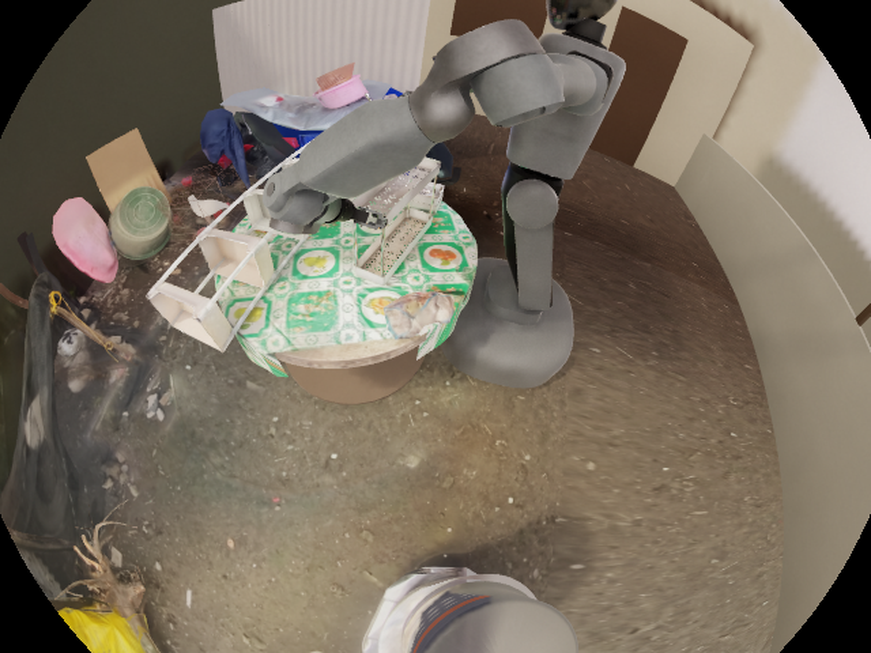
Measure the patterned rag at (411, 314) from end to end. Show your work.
Actual size ≈ 19.9 cm
Edges: (386, 324), (454, 298)
Size in the image = √((454 - 386)² + (324 - 298)²) = 73 px
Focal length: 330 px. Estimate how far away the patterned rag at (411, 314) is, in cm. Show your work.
Depth = focal length · actual size / size in the image = 330 · 19.9 / 73 = 90.0 cm
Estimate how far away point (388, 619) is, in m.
0.66
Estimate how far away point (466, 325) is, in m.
1.19
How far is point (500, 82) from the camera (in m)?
0.25
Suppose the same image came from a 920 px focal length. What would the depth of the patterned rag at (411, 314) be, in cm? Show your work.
Depth = focal length · actual size / size in the image = 920 · 19.9 / 73 = 250.8 cm
